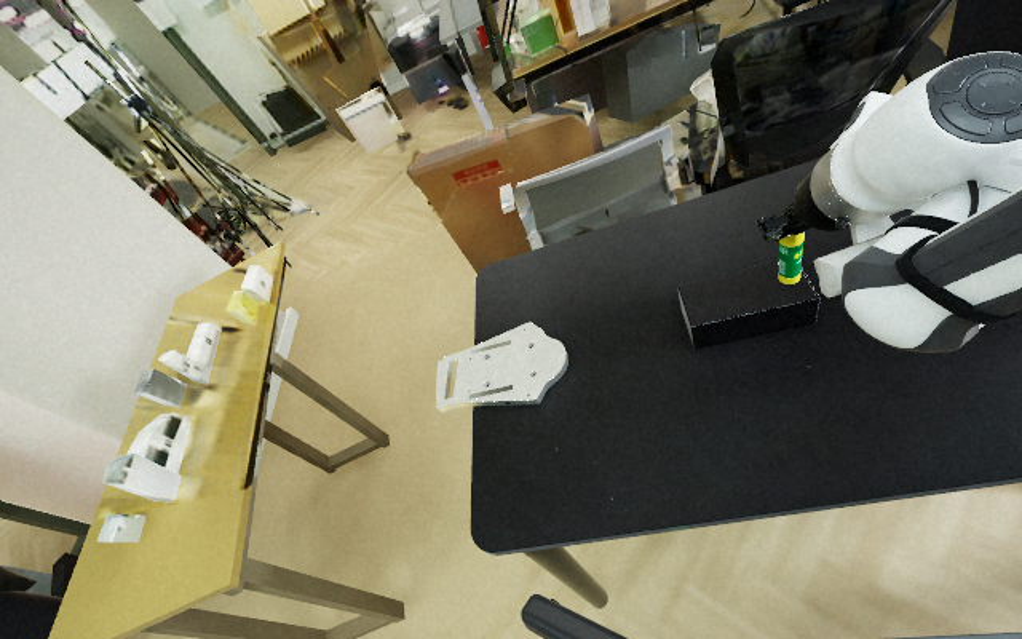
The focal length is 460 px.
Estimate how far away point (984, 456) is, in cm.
60.0
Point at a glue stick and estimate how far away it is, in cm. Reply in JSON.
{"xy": [792, 273], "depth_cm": 69.6}
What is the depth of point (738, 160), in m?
1.367
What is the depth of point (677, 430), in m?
0.767
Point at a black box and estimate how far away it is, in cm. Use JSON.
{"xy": [701, 301], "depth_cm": 81.5}
